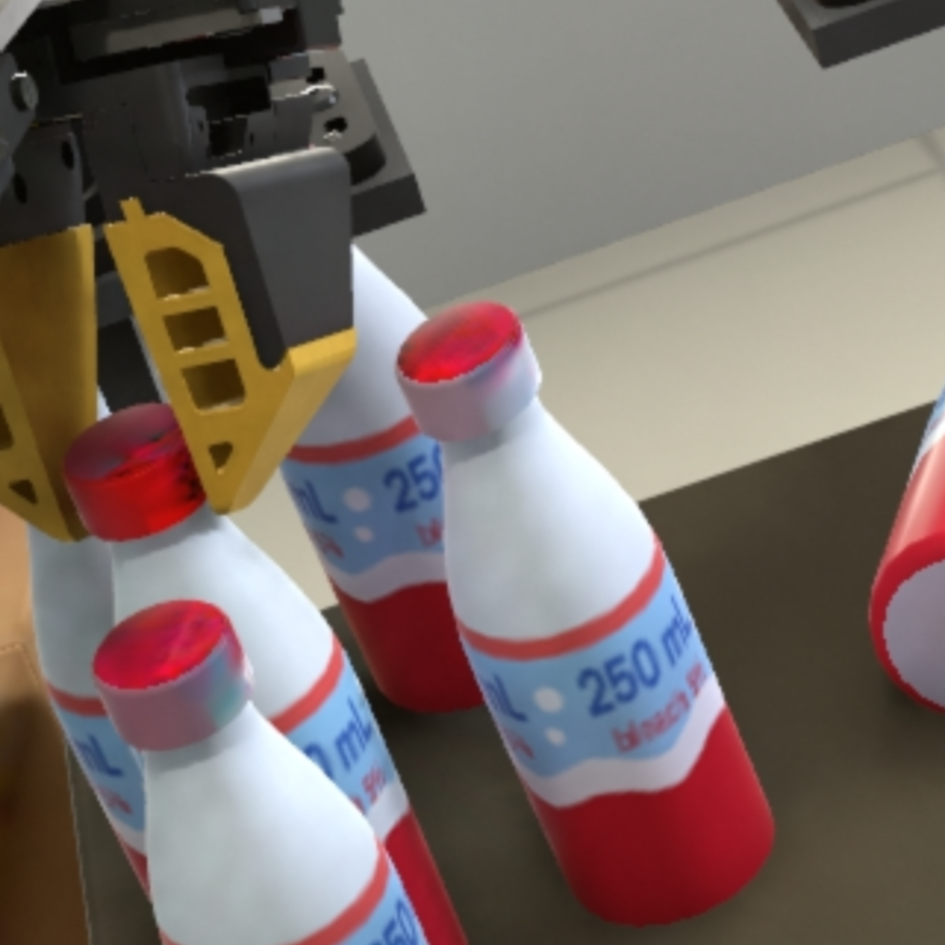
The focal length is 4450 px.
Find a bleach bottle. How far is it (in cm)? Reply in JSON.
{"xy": [551, 637], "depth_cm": 85.0}
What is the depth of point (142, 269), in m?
0.796
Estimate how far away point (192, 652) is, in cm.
77.1
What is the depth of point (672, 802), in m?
0.872
